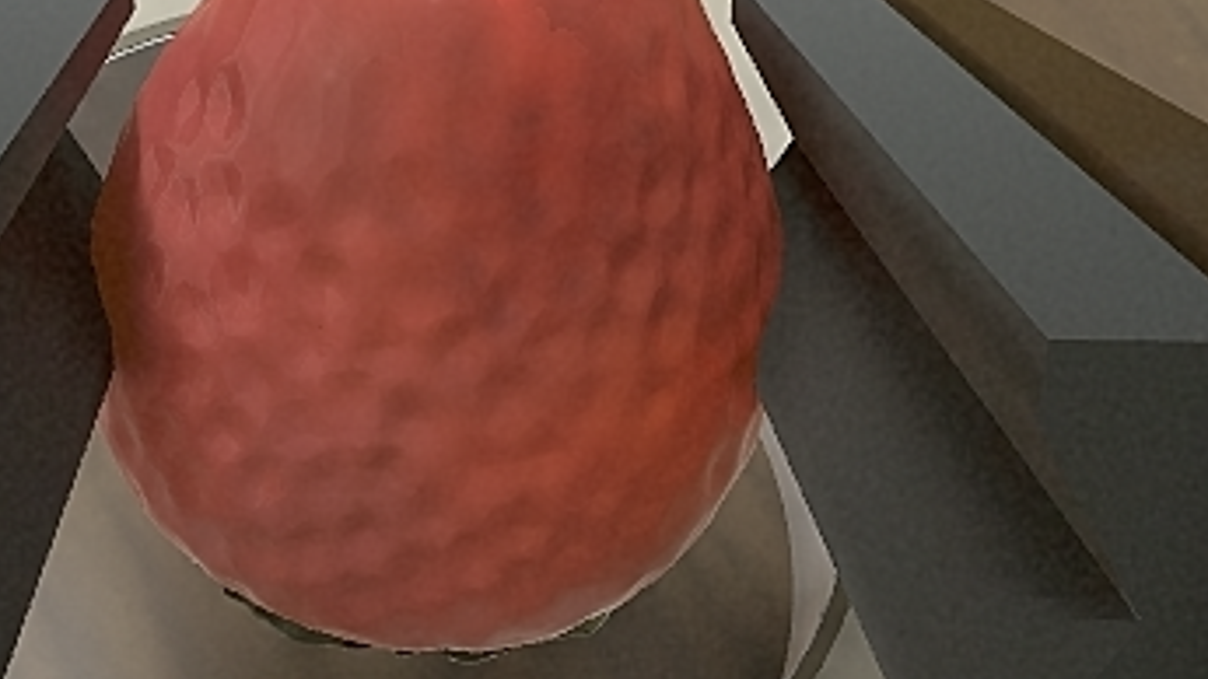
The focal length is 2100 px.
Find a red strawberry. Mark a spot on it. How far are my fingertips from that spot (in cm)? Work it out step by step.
Where the fingertips would meet: pixel (432, 130), depth ≈ 13.1 cm
Red strawberry: pixel (404, 288), depth ≈ 10.3 cm
Ahead = object depth - fingertip depth = 10.3 - 13.1 = -2.8 cm
Right of the fingertips ≈ -0.1 cm
Down from the fingertips ≈ 1.3 cm
Distance = √(ahead² + right² + down²) = √((-2.8)² + (-0.1)² + 1.3²) = 3.1 cm
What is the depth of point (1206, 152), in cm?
8.5
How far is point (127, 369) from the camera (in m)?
0.117
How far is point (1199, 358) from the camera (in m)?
0.066
